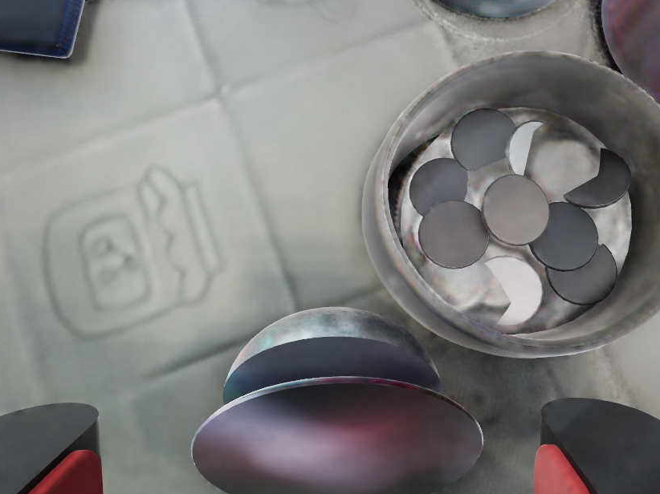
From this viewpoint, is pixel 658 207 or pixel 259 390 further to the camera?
pixel 658 207

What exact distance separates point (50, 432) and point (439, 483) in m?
0.108

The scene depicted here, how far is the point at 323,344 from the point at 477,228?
68 millimetres

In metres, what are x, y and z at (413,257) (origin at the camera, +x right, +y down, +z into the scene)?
(0.029, 0.004, 0.152)

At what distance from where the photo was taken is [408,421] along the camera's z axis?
4.40 inches

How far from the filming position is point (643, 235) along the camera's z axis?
0.475ft

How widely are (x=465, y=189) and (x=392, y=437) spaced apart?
3.33 inches

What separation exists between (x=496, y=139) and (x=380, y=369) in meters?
0.089

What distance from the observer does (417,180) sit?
0.156 metres

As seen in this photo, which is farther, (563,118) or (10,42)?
(10,42)

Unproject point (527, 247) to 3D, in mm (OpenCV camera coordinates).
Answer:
(66, 0, 146)

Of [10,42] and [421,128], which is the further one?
[10,42]

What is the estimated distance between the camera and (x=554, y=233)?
0.474ft

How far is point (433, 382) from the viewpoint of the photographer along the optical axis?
0.128 metres

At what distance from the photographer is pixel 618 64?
0.567 feet

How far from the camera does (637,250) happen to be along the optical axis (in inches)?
5.75

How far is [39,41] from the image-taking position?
178 mm
